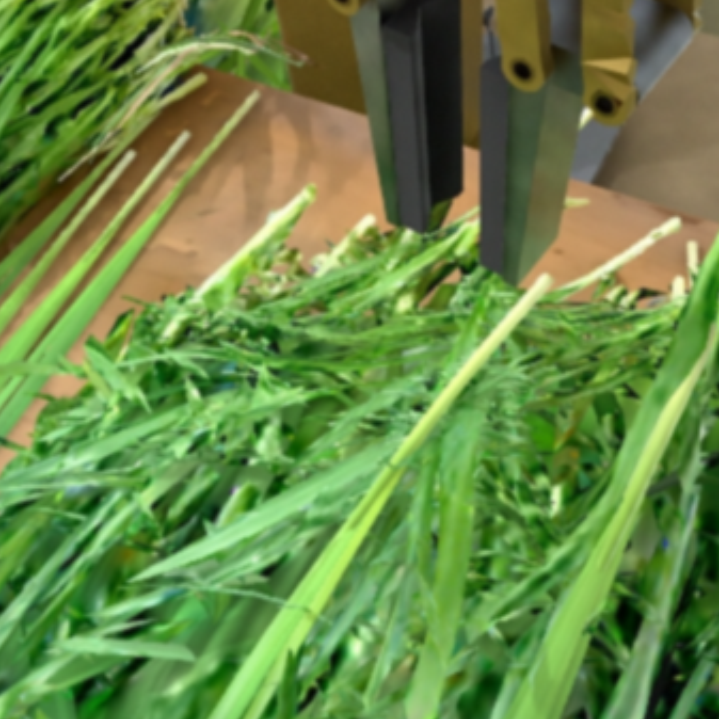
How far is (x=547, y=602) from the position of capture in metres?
0.275

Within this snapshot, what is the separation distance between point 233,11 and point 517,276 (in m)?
0.963

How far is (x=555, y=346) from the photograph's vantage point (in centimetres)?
33.7

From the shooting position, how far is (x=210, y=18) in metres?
1.153

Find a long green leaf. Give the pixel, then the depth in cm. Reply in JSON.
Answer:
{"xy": [282, 634], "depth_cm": 28.1}

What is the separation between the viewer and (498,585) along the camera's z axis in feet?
0.918

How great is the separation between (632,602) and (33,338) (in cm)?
35.6

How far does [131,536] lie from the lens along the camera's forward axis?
33.9cm

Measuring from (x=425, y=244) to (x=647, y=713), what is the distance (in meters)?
0.200

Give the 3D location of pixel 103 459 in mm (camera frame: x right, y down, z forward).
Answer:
(-94, 37, 379)

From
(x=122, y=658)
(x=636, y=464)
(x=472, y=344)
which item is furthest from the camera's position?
(x=472, y=344)

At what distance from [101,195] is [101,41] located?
0.278 feet

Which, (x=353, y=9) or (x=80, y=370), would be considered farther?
(x=80, y=370)

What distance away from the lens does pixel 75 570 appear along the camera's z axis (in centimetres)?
33.9

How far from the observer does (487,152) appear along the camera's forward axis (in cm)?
23.6

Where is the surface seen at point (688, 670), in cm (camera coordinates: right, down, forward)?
(9.1, 8.6, 28.2)

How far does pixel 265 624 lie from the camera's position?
12.26 inches

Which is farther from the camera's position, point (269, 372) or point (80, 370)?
point (80, 370)
